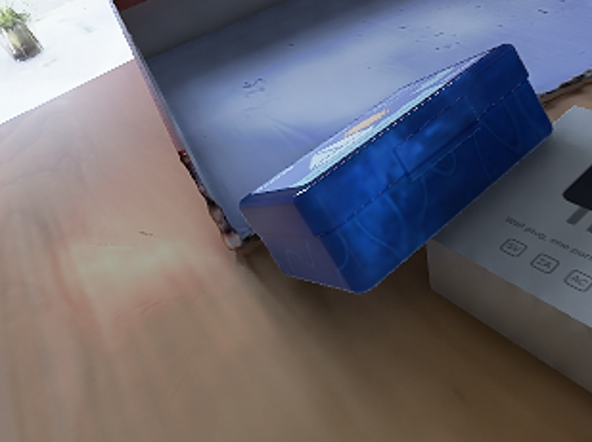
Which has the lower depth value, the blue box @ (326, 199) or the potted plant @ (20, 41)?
the blue box
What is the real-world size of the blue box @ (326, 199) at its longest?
~92 millimetres
